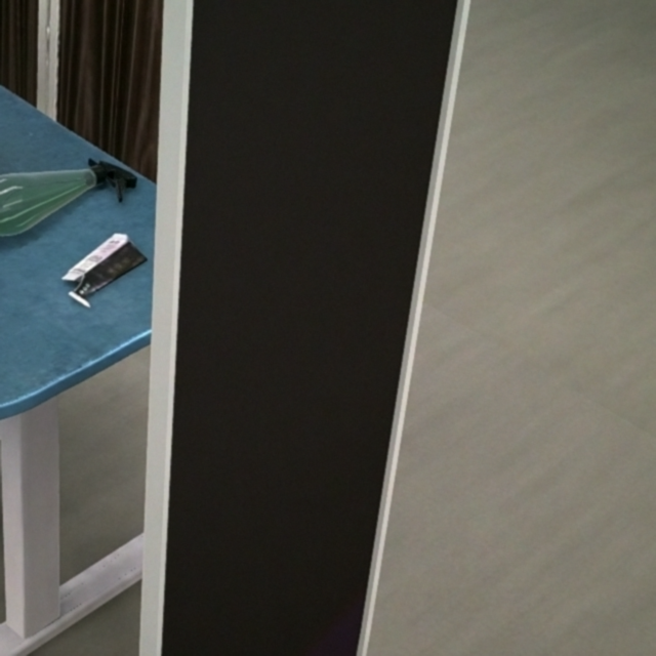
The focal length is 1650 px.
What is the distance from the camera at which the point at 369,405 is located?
79.70 inches

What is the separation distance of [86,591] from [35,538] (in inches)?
9.95

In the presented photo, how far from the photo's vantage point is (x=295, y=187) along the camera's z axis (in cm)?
161.6

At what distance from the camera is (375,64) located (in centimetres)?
165.7

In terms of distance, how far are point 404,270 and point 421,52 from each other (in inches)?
11.83

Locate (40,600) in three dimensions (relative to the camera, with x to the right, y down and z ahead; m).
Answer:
(-0.479, 0.453, 2.745)

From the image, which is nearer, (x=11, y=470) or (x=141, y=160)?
(x=11, y=470)

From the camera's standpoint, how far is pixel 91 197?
2590 millimetres

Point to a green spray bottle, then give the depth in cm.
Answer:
(22,194), 243.4 cm

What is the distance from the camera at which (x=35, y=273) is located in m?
2.41

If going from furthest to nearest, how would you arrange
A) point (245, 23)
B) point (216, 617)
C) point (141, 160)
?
point (141, 160), point (216, 617), point (245, 23)

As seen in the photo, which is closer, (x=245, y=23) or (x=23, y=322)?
(x=245, y=23)

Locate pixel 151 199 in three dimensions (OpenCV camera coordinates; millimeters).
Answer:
(-279, -203, 2602)

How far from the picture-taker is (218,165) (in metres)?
1.47

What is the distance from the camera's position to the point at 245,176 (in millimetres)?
1522

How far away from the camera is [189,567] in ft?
5.78

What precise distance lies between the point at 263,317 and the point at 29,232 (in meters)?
0.92

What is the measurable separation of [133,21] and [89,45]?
128 millimetres
